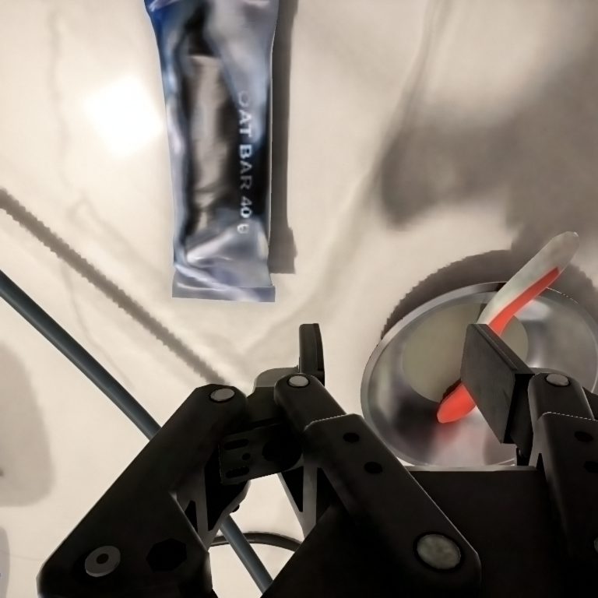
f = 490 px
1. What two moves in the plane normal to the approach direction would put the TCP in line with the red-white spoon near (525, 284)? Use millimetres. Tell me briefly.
Just 63 millimeters right and 8 millimeters up.
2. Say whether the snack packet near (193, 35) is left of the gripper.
Yes.
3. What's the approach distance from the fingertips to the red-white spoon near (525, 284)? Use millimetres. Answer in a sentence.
The red-white spoon near (525, 284) is 39 millimeters ahead.
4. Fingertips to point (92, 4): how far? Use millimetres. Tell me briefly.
approx 184 millimeters
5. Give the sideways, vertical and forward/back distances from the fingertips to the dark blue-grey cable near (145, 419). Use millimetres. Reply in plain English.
109 millimeters left, 70 millimeters down and 60 millimeters forward in the gripper frame.
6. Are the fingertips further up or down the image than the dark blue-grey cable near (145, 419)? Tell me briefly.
In the image, the fingertips appear further up.
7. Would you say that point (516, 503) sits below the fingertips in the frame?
Yes.
